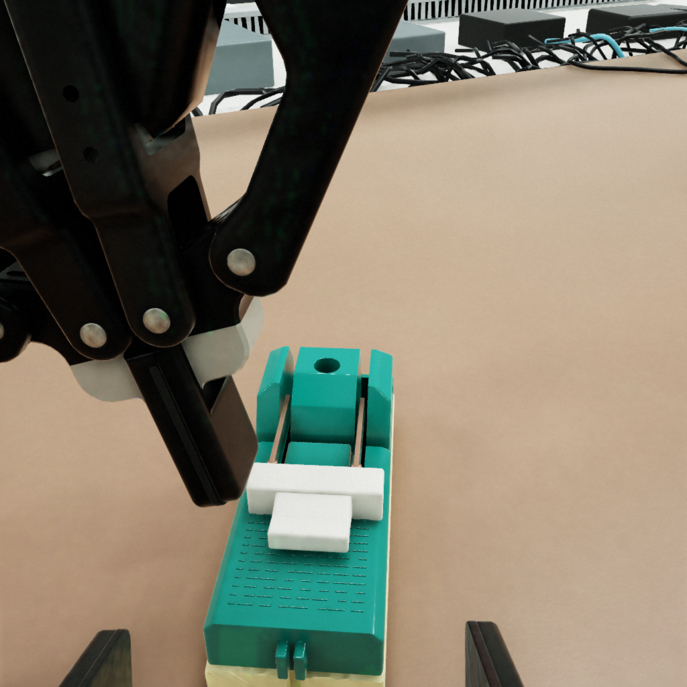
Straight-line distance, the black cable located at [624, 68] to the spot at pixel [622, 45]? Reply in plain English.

distance from the black cable located at [624, 68] to the spot at pixel [622, 45] is roughly 0.229 metres

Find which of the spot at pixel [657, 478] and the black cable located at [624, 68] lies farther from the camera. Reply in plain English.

Out of the spot at pixel [657, 478] and the black cable located at [624, 68], the one further from the camera is the black cable located at [624, 68].

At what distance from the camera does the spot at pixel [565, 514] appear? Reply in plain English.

From where the picture was taken, the spot at pixel [565, 514] is about 0.245 metres away.

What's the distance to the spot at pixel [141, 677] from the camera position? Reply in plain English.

In camera coordinates, the spot at pixel [141, 677] has a depth of 0.197 metres.

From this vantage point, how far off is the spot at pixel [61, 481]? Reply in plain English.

The spot at pixel [61, 481] appears at a camera distance of 0.262 metres.

